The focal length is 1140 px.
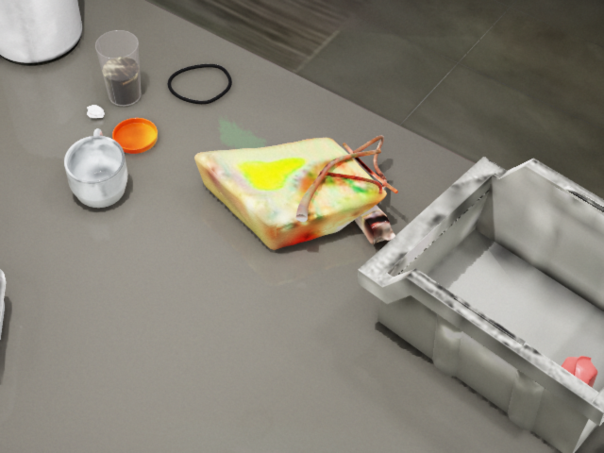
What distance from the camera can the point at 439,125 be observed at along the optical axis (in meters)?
3.078

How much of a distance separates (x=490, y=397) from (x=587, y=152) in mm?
1684

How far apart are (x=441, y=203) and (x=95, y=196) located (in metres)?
0.501

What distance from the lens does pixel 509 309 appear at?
1564mm

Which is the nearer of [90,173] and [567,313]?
[567,313]

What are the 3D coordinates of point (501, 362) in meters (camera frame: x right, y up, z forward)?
(0.244, -0.167, 1.389)

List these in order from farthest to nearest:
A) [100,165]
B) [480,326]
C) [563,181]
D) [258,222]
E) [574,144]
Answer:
1. [574,144]
2. [100,165]
3. [258,222]
4. [563,181]
5. [480,326]

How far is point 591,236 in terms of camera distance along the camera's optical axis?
1496 mm

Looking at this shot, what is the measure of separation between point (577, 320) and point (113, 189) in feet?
2.237

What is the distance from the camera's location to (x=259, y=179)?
162.2 cm

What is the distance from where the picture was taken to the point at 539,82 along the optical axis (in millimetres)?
3188

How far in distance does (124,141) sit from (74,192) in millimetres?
146

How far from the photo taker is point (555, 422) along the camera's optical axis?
1.390 meters

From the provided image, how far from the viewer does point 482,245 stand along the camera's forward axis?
1635mm

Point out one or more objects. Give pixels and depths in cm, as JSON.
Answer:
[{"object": "mug", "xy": [103, 159], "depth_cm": 170.9}, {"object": "orange lid", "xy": [135, 131], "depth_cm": 178.1}, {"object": "small yellow bag", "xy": [280, 181], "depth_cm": 162.0}]

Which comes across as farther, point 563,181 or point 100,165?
point 100,165

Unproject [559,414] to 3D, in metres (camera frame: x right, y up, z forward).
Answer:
(0.311, -0.227, 1.372)

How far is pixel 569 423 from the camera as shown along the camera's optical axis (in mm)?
1367
